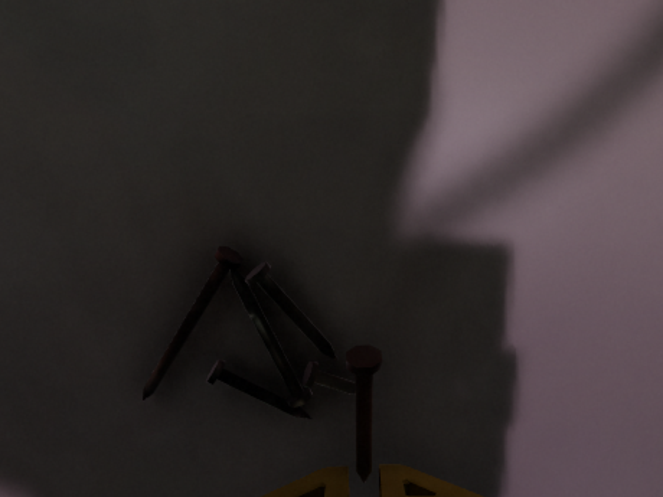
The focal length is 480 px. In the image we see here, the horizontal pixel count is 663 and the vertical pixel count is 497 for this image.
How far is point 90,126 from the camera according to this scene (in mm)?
97

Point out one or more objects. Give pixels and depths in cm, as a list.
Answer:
- loose nail (358, 356): 7.4 cm

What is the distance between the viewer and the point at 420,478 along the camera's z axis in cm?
7.7

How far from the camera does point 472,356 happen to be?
106 millimetres

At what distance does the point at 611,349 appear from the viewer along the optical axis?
0.104 meters

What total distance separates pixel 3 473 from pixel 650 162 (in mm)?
167

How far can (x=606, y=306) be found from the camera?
10.1 cm

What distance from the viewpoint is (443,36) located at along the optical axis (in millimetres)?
88

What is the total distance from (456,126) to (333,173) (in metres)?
0.025

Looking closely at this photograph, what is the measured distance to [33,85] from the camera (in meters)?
0.096

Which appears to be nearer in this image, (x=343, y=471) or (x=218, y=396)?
(x=343, y=471)

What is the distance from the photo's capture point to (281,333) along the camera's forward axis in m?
0.108

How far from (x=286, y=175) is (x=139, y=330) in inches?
1.95

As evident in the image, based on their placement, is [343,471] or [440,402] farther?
[440,402]

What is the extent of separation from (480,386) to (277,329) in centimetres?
4.9

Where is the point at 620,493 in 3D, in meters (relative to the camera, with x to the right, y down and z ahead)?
(0.072, 0.061, 0.115)

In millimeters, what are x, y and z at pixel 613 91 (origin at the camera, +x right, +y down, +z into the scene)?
(52, -29, 89)
